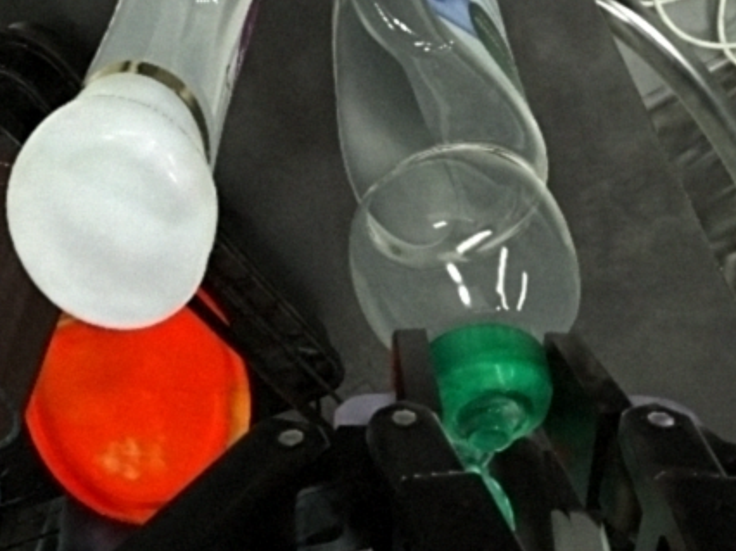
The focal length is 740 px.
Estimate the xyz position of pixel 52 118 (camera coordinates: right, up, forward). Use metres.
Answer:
(-0.071, 0.034, 0.166)

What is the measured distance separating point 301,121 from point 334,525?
1.039 ft

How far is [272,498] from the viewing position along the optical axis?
0.337ft

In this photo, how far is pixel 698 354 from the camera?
536mm

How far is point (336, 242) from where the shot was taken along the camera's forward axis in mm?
462

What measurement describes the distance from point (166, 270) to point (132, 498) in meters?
0.29

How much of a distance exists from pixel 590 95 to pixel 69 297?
11.76 inches

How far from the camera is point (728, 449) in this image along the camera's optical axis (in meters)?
0.12

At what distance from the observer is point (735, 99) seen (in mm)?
1382

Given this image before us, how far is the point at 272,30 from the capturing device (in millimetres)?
373

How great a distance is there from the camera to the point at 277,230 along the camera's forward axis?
454 mm

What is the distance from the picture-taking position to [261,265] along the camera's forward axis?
435mm

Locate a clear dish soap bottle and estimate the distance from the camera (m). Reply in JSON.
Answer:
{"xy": [500, 242], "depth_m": 0.165}

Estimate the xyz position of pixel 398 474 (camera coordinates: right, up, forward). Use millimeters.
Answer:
(4, -29, 104)
